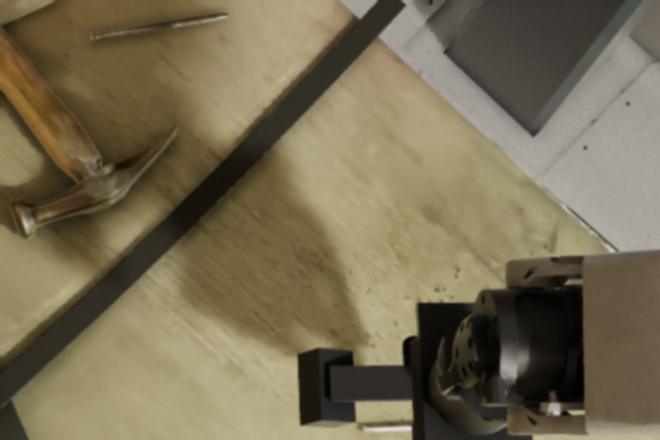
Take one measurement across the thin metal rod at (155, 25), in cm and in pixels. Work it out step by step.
Actual span ≈ 9.5 cm
Edge pixels: (89, 37), (228, 14)
Span in pixels = √((228 − 89)² + (37 − 14)²) = 141 px
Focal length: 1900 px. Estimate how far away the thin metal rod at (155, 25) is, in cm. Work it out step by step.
Distance = focal length × actual span ÷ span in pixels = 1900 × 9.5 ÷ 141 = 128.0 cm
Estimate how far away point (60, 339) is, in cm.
122.3
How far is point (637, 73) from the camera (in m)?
1.893
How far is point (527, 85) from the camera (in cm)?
178.2
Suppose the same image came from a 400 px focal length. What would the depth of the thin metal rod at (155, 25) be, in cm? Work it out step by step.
Distance = focal length × actual span ÷ span in pixels = 400 × 9.5 ÷ 141 = 27.0 cm
